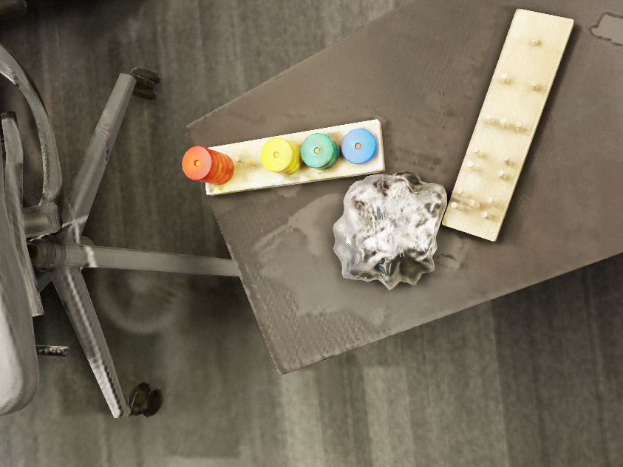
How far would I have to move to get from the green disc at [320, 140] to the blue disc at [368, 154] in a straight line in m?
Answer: about 0.051m
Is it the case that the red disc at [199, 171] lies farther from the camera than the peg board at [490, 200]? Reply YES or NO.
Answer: YES
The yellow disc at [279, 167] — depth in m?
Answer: about 0.669m
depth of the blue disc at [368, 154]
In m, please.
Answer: about 0.658m
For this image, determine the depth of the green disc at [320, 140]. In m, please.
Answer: about 0.665m
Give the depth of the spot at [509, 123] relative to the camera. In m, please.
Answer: about 0.620m
